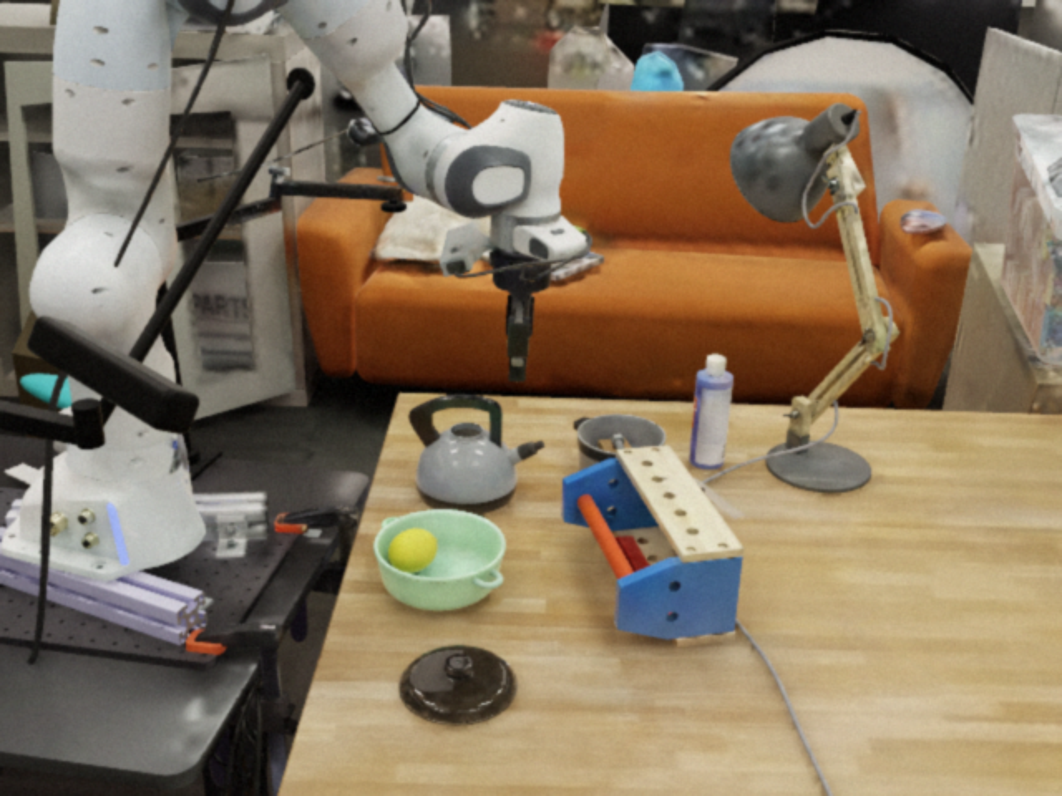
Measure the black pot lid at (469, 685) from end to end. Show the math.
Real span ≈ 12.4 cm
Edges: (398, 685), (517, 685)
Span in the image = 517 - 398 = 119 px
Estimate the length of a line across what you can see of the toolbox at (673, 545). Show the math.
Real span ≈ 13.7 cm
Edges: (614, 575), (723, 520)
Span in the image = √((723 - 614)² + (575 - 520)²) = 122 px
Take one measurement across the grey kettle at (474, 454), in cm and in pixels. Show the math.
Real span ≈ 15.2 cm
Edges: (420, 454), (533, 454)
Span in the image = 533 - 420 = 113 px
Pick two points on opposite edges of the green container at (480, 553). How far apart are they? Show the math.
Real span ≈ 14.5 cm
Edges: (377, 559), (502, 559)
Span in the image = 502 - 377 = 125 px
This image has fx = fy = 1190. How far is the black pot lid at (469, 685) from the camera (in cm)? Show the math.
Depth = focal length × real span / span in the image = 1190 × 12.4 / 119 = 124.0 cm
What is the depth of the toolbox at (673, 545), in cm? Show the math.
Depth = focal length × real span / span in the image = 1190 × 13.7 / 122 = 133.6 cm
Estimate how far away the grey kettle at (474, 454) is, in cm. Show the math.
Depth = focal length × real span / span in the image = 1190 × 15.2 / 113 = 160.1 cm
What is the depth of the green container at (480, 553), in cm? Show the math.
Depth = focal length × real span / span in the image = 1190 × 14.5 / 125 = 138.0 cm
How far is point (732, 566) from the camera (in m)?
1.30
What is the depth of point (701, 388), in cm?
166.2
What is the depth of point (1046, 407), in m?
1.91
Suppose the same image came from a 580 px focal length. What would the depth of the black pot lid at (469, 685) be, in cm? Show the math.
Depth = focal length × real span / span in the image = 580 × 12.4 / 119 = 60.4 cm
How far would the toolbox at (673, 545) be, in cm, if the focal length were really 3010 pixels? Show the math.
Depth = focal length × real span / span in the image = 3010 × 13.7 / 122 = 338.0 cm
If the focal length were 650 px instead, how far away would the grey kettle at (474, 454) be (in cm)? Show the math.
Depth = focal length × real span / span in the image = 650 × 15.2 / 113 = 87.4 cm
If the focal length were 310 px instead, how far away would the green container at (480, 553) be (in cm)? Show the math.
Depth = focal length × real span / span in the image = 310 × 14.5 / 125 = 36.0 cm
